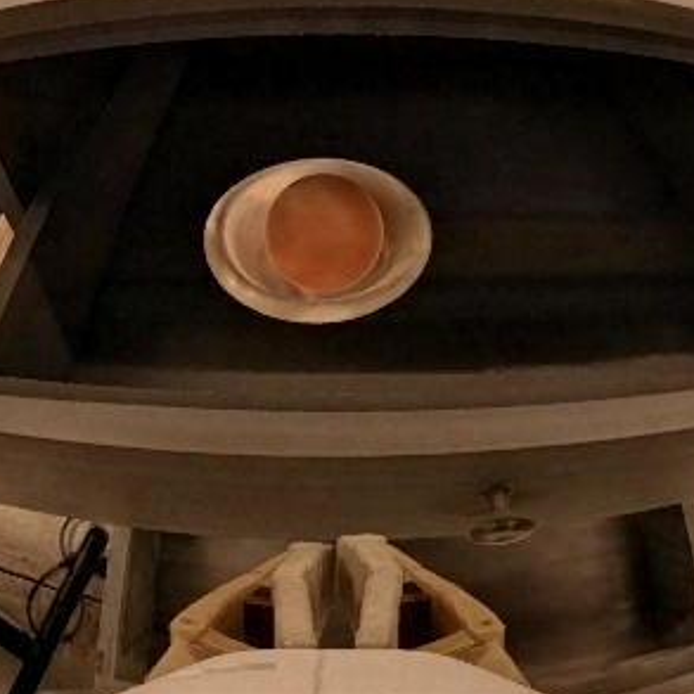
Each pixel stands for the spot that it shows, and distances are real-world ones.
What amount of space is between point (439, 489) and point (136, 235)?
306mm

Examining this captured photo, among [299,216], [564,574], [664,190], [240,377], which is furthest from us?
[564,574]

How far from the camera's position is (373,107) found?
0.503 m

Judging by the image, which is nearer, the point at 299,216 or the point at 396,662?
the point at 396,662

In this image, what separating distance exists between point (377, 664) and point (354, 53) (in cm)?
61.9

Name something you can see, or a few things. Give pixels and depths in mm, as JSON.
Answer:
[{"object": "orange", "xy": [318, 233], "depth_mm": 318}, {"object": "black table", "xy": [88, 562], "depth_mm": 761}]

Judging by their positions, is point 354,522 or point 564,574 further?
point 564,574

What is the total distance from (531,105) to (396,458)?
1.515ft

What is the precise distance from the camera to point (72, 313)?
1.106ft

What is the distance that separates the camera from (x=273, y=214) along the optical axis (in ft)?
1.093

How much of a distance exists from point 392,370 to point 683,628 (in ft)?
1.312

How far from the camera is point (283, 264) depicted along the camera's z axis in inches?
13.26

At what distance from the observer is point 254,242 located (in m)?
0.384

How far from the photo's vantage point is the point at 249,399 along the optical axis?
0.233m

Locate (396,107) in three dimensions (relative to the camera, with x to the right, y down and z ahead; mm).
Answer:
(50, -235, 503)

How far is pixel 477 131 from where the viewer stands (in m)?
0.483

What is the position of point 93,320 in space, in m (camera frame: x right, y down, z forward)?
(-0.179, -0.014, 0.360)

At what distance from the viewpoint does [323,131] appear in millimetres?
480
